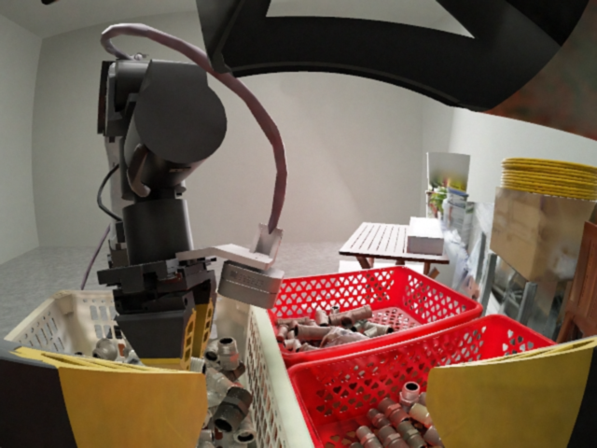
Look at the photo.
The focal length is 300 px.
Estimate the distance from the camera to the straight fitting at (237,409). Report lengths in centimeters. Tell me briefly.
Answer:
Around 24.0cm.
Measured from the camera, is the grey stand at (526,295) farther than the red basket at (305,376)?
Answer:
yes
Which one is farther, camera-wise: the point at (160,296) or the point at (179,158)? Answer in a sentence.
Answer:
The farther one is the point at (160,296).
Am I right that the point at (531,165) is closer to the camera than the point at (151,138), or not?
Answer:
no
